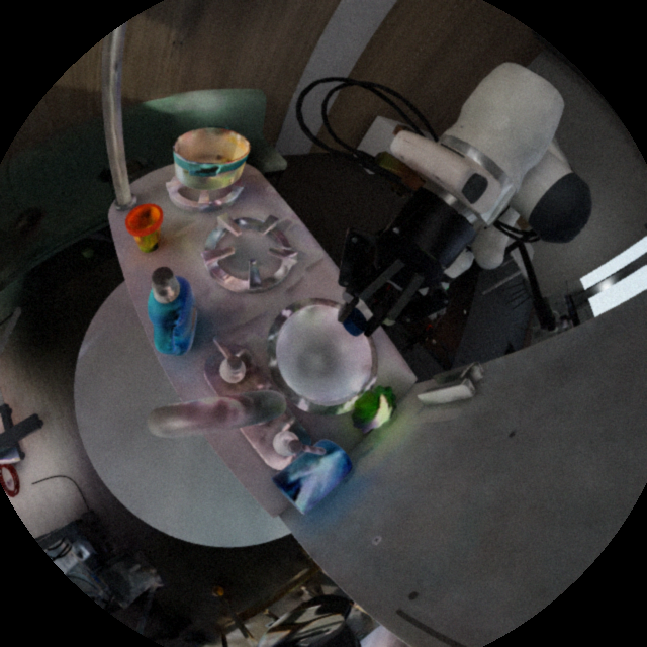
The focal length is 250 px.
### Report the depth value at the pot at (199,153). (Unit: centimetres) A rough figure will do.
34

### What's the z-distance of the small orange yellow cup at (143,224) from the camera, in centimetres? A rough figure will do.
27

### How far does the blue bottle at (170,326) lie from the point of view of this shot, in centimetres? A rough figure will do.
18

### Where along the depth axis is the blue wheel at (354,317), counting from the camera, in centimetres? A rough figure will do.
29

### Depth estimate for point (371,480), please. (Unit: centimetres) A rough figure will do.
21

